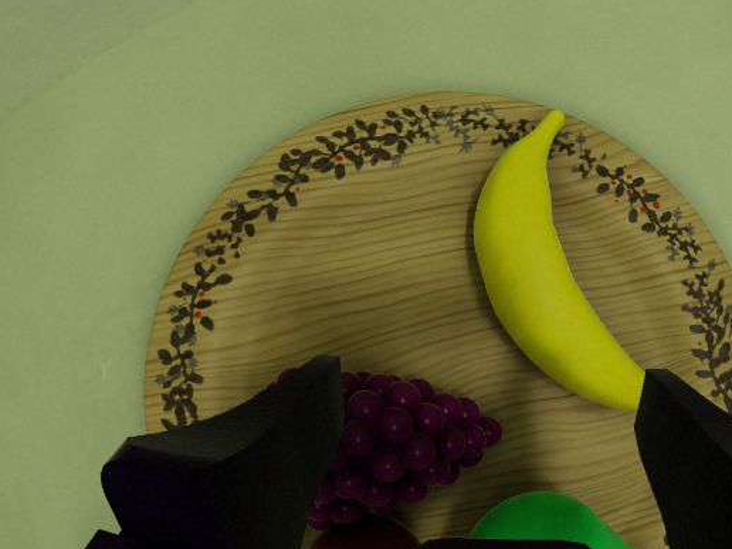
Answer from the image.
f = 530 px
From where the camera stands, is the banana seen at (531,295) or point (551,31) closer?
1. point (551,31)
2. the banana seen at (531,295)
2
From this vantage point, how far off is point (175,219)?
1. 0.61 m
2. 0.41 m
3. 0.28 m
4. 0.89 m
3
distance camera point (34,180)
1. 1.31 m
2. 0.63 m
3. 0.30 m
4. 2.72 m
3
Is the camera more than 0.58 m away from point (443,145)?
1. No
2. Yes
1
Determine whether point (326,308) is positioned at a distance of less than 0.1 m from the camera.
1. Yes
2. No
2
